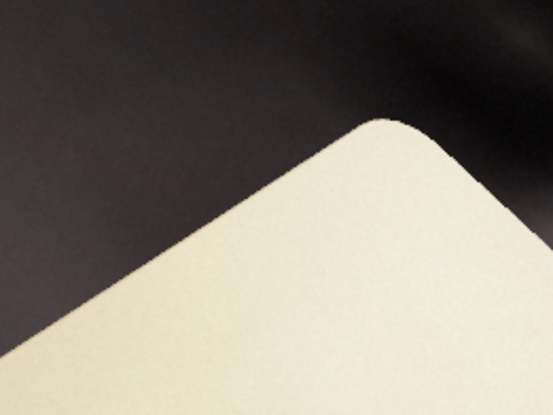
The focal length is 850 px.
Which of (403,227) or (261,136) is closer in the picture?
(403,227)

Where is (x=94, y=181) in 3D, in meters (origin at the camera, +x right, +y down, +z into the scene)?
(-0.304, -0.044, 1.405)

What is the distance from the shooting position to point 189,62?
166.5cm

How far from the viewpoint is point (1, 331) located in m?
1.192

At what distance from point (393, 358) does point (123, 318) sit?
153 mm

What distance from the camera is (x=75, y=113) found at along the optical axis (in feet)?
4.821

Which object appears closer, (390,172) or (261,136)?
(390,172)

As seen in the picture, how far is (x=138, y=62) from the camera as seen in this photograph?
5.271ft

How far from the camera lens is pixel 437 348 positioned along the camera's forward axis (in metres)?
0.512

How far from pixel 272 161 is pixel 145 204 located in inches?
11.33

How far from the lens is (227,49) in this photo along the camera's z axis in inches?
68.24

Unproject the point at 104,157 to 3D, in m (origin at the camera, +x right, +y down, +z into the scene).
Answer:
(-0.294, -0.085, 1.442)

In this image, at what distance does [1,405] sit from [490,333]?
290mm

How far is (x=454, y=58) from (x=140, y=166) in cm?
91.4

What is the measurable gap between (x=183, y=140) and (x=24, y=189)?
32.2cm

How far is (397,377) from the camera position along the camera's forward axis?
0.488m

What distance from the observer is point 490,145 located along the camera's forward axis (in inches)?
74.74

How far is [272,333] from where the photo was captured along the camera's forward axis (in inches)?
18.48

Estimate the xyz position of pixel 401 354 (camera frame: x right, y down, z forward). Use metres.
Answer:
(0.067, 0.079, 0.498)

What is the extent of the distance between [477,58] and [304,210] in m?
1.657
